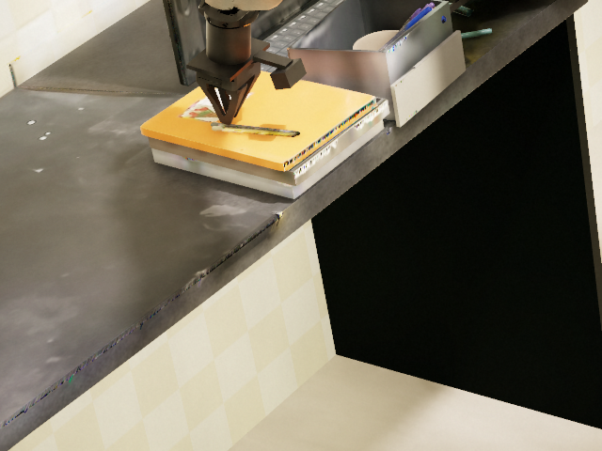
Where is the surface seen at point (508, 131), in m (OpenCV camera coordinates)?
(0.332, -0.151, 3.518)

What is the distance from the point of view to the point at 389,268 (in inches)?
151.65

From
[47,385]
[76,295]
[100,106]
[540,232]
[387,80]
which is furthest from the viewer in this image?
[540,232]

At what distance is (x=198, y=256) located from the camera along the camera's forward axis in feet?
8.995

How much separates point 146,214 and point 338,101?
297mm

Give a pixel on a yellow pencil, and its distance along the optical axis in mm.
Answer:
(241,131), 2879 mm

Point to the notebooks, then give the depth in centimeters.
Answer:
[340,149], 286.2 centimeters

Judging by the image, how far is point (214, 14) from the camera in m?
2.794

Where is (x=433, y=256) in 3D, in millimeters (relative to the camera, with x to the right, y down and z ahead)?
(226, 52, 3769)

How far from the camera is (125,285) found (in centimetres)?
270.9

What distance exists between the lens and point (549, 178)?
11.527 feet

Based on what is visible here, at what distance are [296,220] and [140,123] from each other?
365 millimetres

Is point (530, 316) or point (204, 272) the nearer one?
point (204, 272)

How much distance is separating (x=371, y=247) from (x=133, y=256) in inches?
44.83

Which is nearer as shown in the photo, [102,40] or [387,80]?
[387,80]

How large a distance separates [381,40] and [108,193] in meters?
0.463

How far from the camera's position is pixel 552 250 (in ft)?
11.774

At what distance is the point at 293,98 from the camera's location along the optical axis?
2945mm

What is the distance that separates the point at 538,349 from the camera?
146.59 inches
